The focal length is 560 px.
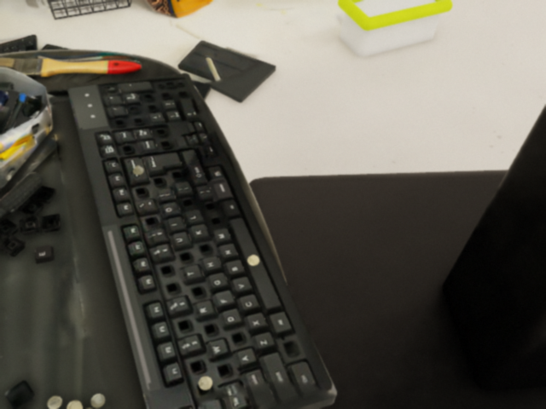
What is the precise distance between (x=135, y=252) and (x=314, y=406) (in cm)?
20.5

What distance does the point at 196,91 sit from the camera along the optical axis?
2.173ft

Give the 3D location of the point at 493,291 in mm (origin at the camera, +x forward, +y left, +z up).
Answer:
(593, -234, -93)

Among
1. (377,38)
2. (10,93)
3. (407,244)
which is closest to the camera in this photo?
(10,93)

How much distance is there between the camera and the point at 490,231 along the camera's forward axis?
23.39 inches

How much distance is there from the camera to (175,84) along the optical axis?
0.667m

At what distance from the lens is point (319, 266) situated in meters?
0.735

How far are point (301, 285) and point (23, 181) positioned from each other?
350 millimetres

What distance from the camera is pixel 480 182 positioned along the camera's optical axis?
2.806 feet

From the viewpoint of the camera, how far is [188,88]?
66.5cm

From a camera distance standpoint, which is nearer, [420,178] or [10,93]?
[10,93]

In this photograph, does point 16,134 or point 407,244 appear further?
point 407,244

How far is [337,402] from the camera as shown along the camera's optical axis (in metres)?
0.620

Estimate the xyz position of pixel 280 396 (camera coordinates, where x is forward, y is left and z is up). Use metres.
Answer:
(0.430, -0.006, -0.148)

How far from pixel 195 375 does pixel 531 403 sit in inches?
16.35

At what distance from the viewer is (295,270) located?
72.8cm

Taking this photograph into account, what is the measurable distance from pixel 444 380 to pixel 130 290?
38.3cm

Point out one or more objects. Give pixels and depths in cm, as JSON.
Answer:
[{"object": "loose keycap", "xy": [20, 394], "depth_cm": 43.1}, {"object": "long screwdriver", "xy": [20, 198], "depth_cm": 54.5}, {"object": "black keyboard", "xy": [230, 306], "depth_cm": 47.9}, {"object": "paint brush", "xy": [46, 67], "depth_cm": 68.1}]
